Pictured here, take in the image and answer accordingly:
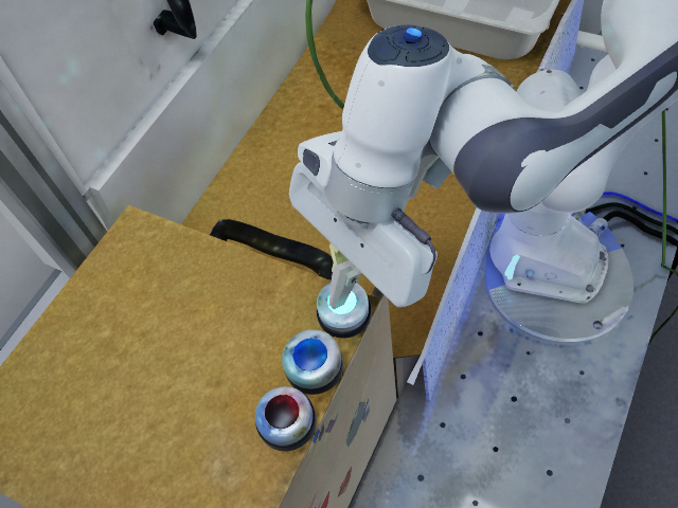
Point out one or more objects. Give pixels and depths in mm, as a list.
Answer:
- round button (303, 355): 805 mm
- white button (290, 438): 763 mm

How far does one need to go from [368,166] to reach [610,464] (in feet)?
2.601

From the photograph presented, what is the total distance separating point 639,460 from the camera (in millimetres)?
1920

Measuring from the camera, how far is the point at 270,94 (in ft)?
4.556

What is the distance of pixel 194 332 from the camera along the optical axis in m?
0.881

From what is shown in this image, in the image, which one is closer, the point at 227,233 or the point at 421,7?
the point at 227,233

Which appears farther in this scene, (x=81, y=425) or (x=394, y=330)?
(x=394, y=330)

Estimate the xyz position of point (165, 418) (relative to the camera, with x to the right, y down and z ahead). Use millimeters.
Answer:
(-208, 198, 824)

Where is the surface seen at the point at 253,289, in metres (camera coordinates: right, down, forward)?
(-0.113, 0.047, 0.907)

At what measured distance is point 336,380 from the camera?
818mm

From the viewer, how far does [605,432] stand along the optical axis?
1181mm

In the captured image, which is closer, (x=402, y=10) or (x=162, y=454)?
(x=162, y=454)

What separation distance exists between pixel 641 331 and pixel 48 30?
1.095m

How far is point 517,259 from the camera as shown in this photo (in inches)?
49.86

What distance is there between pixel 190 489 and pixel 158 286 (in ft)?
0.911

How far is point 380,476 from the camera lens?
1.179m

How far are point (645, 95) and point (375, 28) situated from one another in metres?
0.932

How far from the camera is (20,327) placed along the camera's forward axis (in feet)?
4.615
